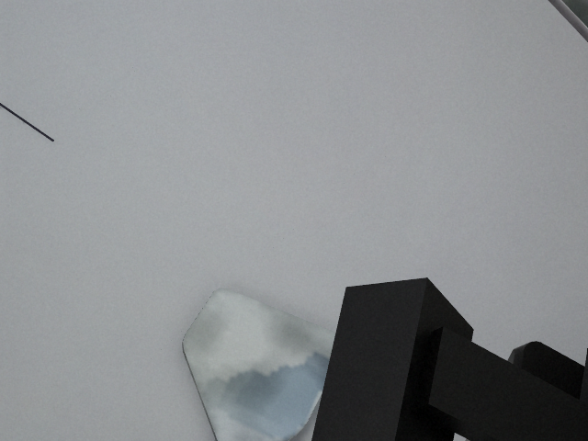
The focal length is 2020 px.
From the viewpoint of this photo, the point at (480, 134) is 69 cm away.
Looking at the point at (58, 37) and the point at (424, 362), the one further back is the point at (58, 37).
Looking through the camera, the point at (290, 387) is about 62 cm away.
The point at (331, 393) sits 46 cm from the camera.
